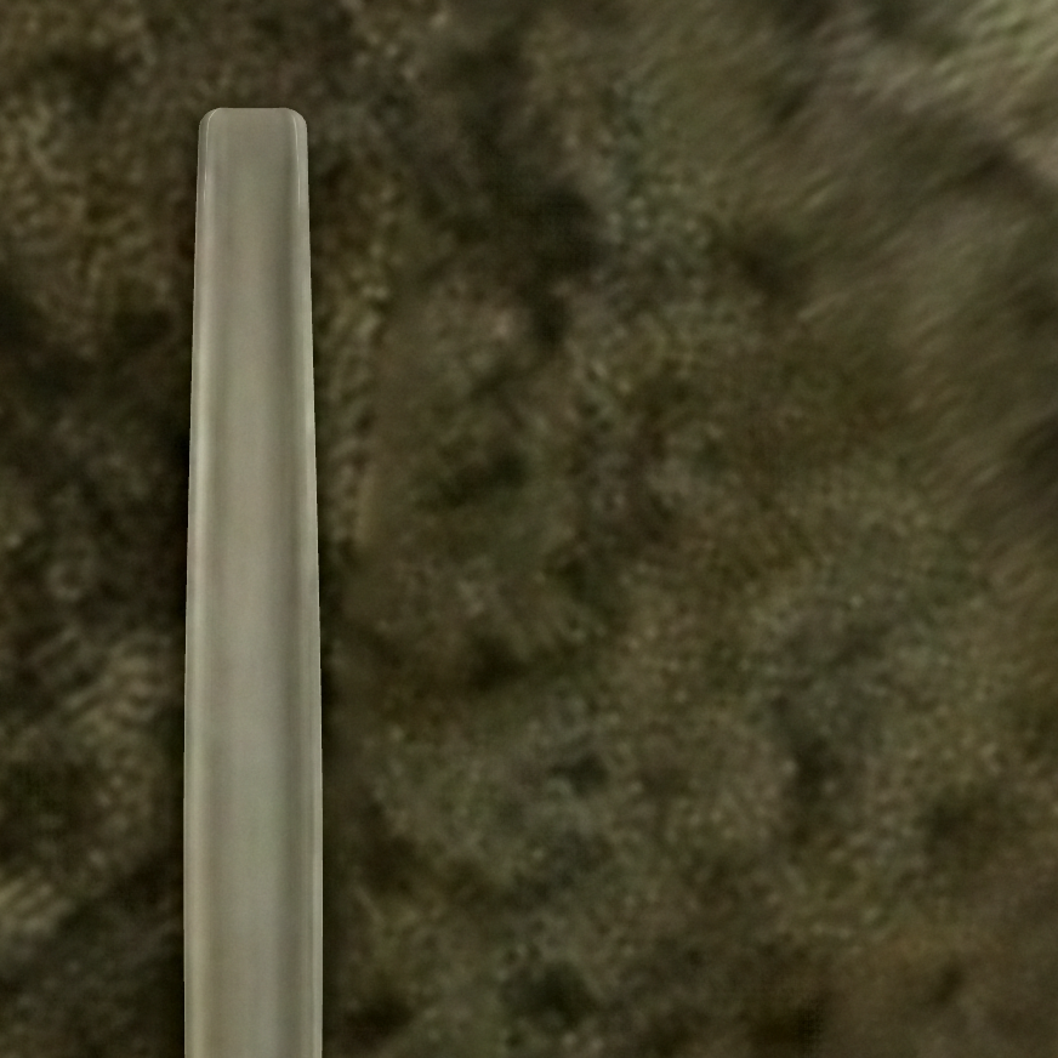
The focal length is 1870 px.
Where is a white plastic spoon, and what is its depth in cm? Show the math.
Pixel: (265, 735)
Edge pixels: (184, 803), (322, 803)
Apparent span = 322 - 184 = 138 px
Actual span: about 1.1 cm
Depth = focal length * actual span / apparent span = 1870 * 1.1 / 138 = 14.9 cm
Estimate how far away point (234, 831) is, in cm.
14.9
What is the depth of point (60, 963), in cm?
15.0
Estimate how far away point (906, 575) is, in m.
0.152
